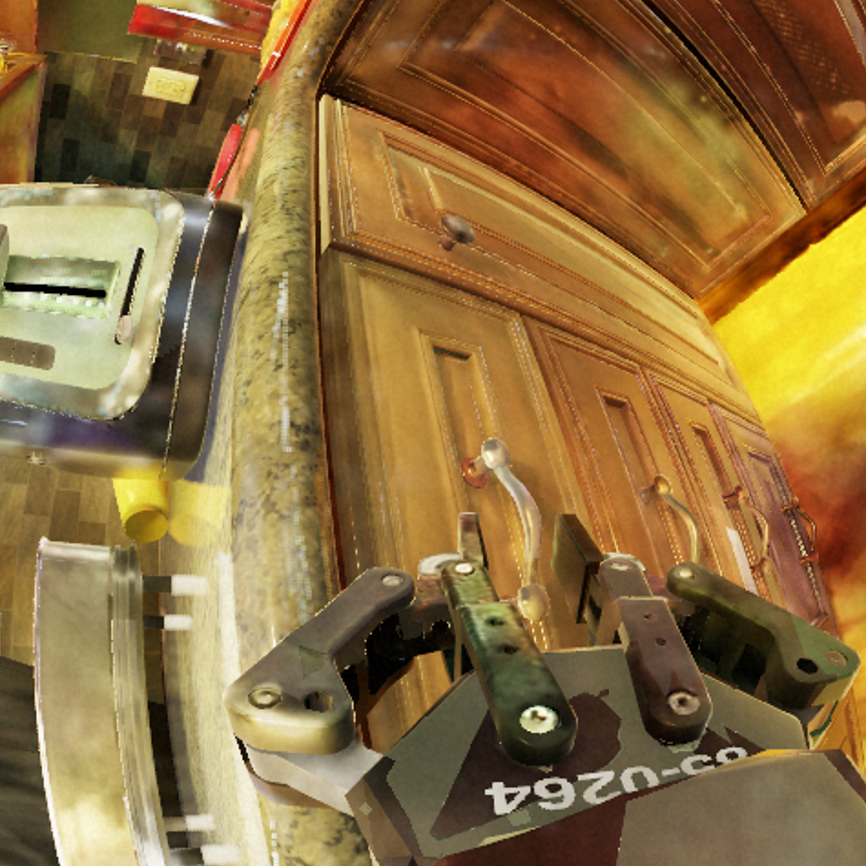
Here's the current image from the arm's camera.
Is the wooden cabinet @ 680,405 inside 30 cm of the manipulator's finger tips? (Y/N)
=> N
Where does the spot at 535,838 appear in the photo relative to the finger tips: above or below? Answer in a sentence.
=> In the photo, the spot at 535,838 is below the finger tips.
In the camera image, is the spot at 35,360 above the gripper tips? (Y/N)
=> Y.
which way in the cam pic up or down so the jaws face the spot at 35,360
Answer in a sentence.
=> Camera frame says up.
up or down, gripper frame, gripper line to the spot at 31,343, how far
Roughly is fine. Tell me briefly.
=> Estimate: 8 cm up.
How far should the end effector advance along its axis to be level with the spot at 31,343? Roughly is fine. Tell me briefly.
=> About 4 cm, forward only.
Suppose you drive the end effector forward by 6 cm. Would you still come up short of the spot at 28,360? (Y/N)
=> N
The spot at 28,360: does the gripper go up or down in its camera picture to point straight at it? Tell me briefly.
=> Up, toward the spot at 28,360.
